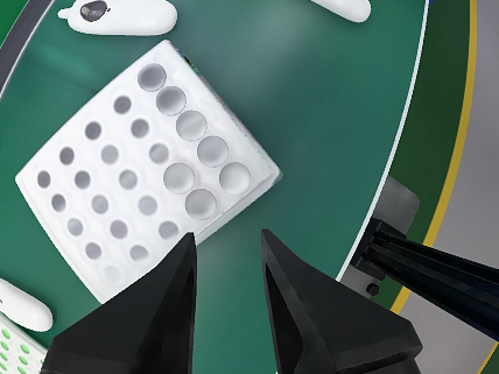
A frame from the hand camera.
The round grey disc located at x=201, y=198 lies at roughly 0.169 m from the camera.
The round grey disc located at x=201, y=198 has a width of 0.020 m.
